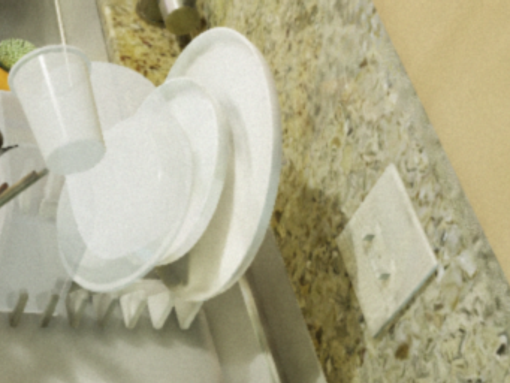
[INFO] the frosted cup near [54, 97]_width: 6.2 centimetres
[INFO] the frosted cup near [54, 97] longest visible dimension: 11.2 centimetres
